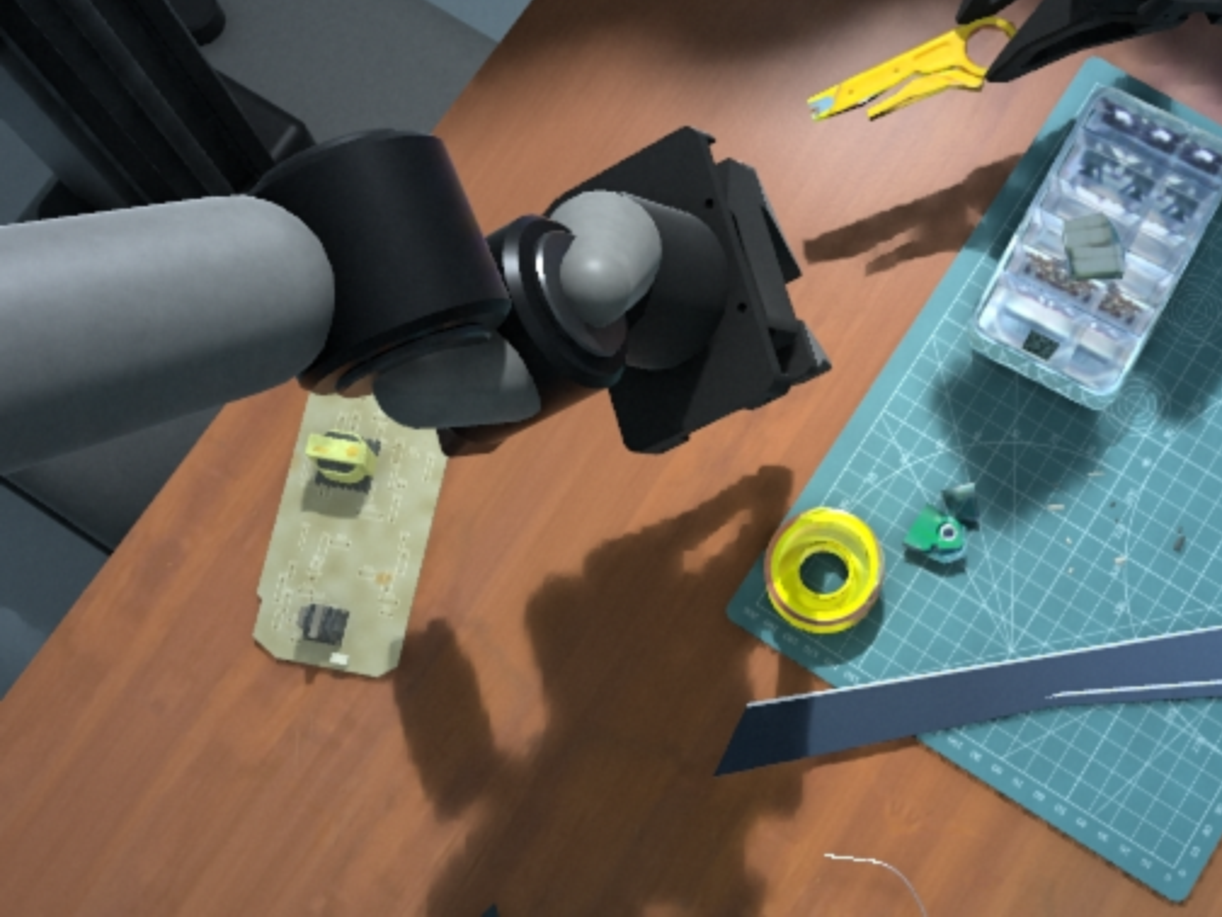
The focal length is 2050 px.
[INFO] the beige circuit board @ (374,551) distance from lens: 870 mm.
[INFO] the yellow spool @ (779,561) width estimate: 50 mm.
